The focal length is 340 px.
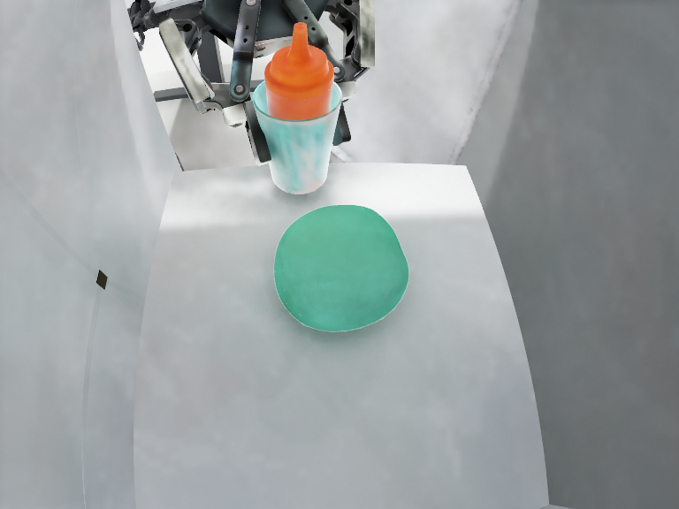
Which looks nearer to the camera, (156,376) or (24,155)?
(24,155)

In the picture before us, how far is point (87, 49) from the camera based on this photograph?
0.350ft

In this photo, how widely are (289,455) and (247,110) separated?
0.188 meters

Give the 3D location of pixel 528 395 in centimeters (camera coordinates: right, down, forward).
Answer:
(11.6, 8.6, 17.2)

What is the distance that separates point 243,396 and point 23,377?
0.113 meters

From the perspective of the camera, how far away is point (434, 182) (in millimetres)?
250

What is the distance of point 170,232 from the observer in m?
0.212

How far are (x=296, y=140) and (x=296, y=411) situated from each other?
0.473 ft

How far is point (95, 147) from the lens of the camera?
0.130 m

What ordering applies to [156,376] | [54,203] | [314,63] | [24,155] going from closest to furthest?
[24,155], [54,203], [314,63], [156,376]

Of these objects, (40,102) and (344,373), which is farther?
(344,373)

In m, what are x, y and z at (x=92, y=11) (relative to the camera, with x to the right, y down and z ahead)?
(-0.120, -0.118, 0.101)

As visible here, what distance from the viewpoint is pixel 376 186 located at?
243mm

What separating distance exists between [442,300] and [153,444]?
0.191 metres

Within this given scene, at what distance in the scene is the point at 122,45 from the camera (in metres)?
0.138

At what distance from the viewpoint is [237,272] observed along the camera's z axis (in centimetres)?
20.1

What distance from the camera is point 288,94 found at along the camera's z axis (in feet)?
0.476
